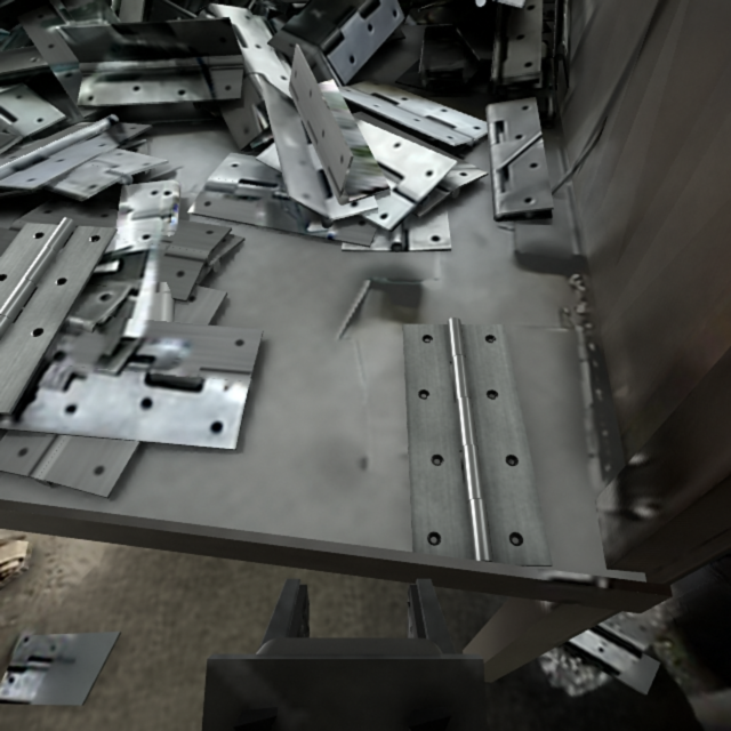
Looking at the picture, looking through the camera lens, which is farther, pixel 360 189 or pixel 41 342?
pixel 360 189

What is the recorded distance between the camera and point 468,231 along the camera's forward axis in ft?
1.117

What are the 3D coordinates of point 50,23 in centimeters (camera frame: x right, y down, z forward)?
(-25.9, -28.2, 43.2)

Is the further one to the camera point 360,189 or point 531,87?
point 531,87

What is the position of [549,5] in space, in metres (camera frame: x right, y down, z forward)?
(0.158, -0.308, 0.449)

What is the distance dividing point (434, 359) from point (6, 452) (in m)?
0.209

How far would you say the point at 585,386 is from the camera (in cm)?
26.7

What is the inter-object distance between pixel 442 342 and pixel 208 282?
0.471 ft

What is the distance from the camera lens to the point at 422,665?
0.051 metres

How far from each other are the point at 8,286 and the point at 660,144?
1.101ft

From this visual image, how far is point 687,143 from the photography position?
0.727 ft

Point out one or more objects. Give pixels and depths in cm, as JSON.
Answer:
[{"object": "grey metal hinge", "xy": [476, 528], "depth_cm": 21.6}, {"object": "steel hinge", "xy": [189, 75], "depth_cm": 39.9}]

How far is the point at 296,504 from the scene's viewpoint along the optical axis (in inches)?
9.06

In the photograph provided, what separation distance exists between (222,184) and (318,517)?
245mm

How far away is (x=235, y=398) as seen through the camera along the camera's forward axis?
25.2cm

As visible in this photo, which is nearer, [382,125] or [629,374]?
[629,374]

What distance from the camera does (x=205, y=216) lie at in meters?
0.348

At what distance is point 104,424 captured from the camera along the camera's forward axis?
0.798 ft
